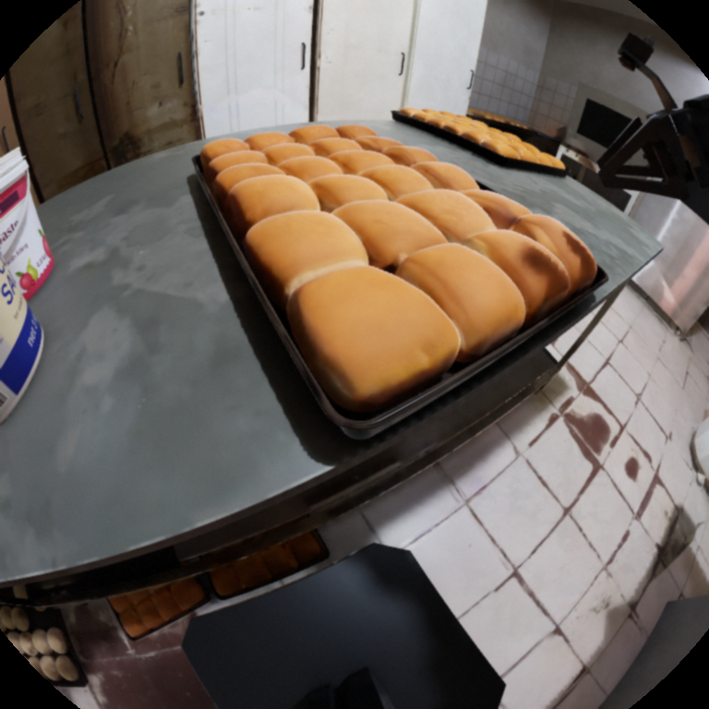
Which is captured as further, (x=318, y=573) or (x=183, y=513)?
(x=318, y=573)

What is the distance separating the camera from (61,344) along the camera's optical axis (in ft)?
0.666

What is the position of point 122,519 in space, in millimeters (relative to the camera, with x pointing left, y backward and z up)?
(140, -131, -100)

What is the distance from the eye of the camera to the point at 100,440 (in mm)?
158

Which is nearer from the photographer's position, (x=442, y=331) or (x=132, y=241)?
(x=442, y=331)

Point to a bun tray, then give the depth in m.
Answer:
[328, 552], 0.762 m

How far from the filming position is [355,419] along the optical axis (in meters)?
0.185

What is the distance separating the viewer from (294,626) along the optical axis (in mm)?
478

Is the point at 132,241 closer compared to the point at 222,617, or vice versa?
the point at 132,241

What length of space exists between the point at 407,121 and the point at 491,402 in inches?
38.72

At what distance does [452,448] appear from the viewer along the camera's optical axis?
0.816m

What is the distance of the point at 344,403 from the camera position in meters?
0.175

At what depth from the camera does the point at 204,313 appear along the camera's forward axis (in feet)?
0.775

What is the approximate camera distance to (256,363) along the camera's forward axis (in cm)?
21.0

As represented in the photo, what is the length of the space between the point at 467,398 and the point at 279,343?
0.475ft

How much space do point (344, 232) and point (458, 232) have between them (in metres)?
0.115

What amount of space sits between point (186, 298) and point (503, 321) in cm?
26.3

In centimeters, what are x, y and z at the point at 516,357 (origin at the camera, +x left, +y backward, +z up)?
(-13.3, -23.0, -0.3)
